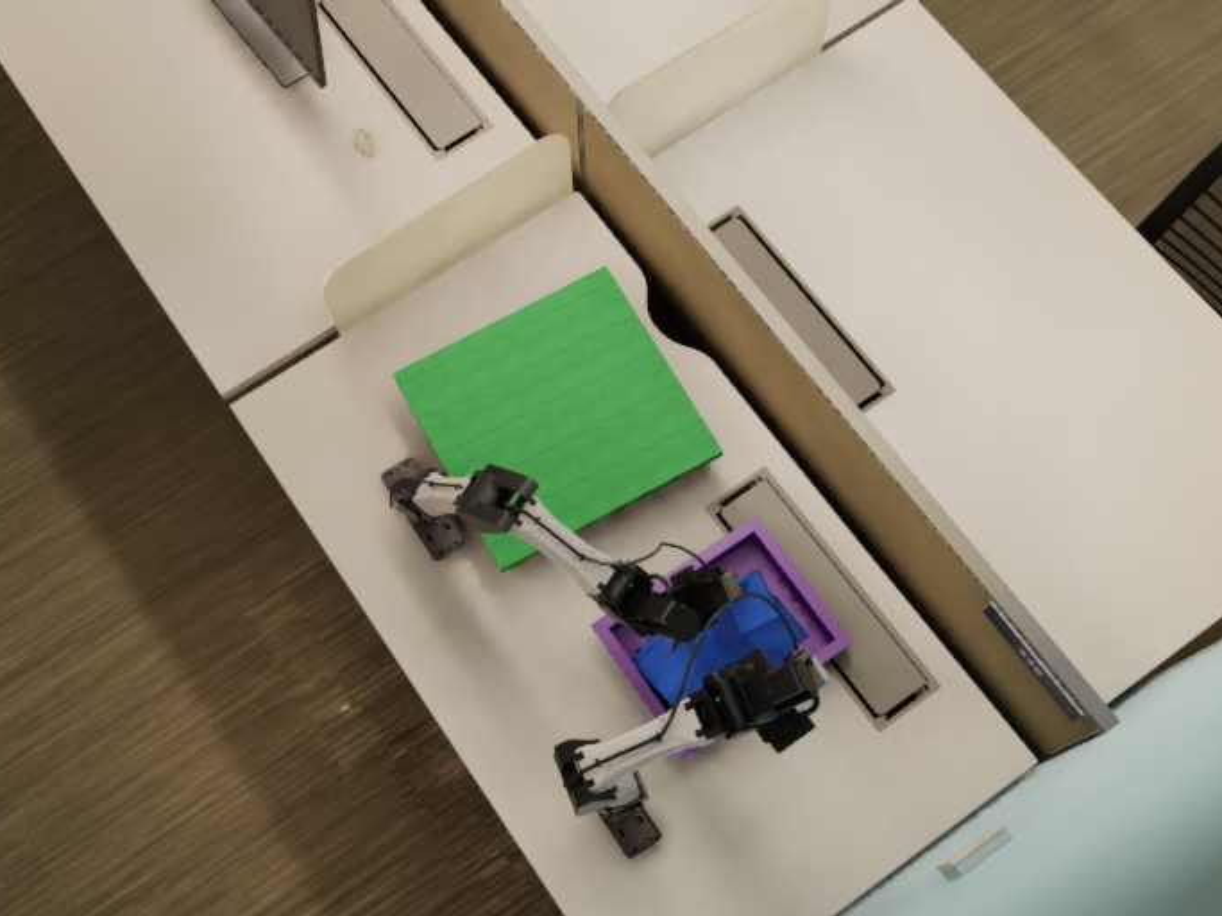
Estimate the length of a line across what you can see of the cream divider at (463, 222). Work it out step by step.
Actual size ≈ 54.4 cm
Opposite edges: (327, 307), (570, 157)
Size in the image = √((570 − 327)² + (307 − 157)²) = 286 px
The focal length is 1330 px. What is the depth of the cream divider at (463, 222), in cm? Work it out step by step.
Depth = focal length × actual size / size in the image = 1330 × 54.4 / 286 = 253.0 cm
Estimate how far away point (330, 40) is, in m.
2.77
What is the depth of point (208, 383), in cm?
346.8
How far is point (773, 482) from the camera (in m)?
2.43
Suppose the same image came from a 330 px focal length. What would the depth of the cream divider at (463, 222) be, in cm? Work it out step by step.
Depth = focal length × actual size / size in the image = 330 × 54.4 / 286 = 62.8 cm
